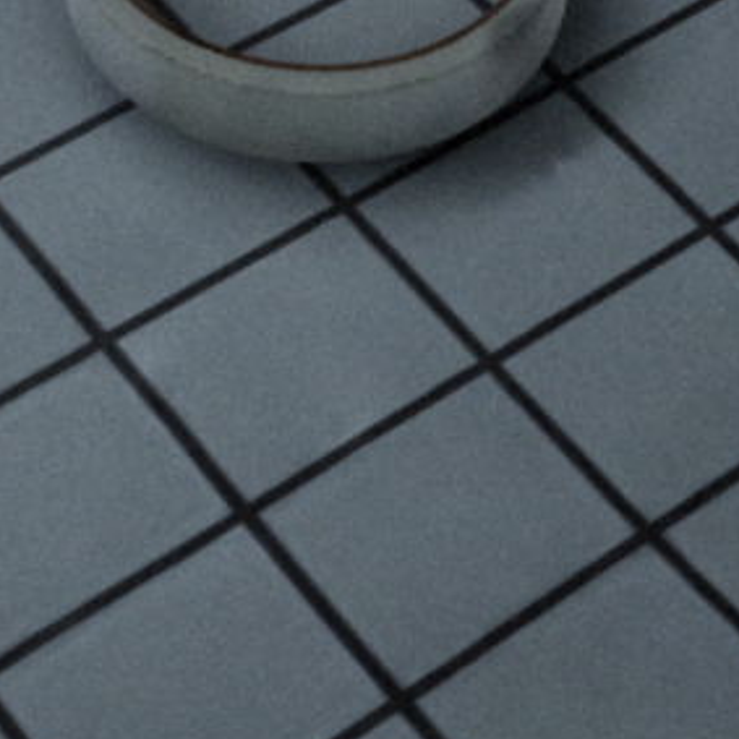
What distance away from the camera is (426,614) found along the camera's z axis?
14.56 inches

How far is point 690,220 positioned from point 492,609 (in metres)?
0.082

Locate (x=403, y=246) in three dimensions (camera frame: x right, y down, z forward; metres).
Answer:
(0.006, -0.020, 0.408)

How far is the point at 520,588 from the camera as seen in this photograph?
1.222ft

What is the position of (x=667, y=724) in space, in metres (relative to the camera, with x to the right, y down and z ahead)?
(0.043, 0.051, 0.358)

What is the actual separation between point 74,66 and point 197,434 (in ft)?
0.260

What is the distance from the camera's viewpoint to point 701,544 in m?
0.377

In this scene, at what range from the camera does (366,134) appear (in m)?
0.412

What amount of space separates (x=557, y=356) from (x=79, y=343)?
2.99 inches

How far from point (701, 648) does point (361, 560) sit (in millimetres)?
52

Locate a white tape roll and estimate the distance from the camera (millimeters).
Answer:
(280, 105), 406 millimeters

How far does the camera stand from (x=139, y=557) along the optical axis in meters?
0.374

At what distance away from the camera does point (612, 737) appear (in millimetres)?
357

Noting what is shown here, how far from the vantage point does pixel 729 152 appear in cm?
42.1

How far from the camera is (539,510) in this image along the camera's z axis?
0.380m
